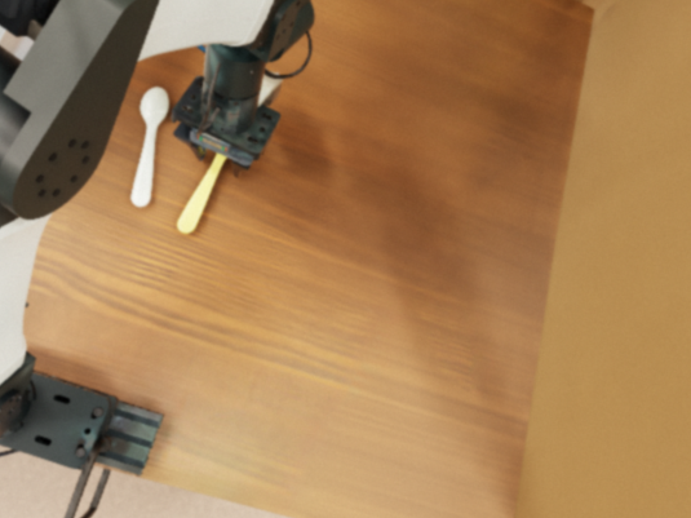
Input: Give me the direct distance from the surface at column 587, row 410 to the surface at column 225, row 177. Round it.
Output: approximately 19 inches
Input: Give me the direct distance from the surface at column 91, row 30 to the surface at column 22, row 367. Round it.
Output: approximately 12 inches
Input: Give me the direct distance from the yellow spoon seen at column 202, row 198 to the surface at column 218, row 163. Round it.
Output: approximately 2 inches
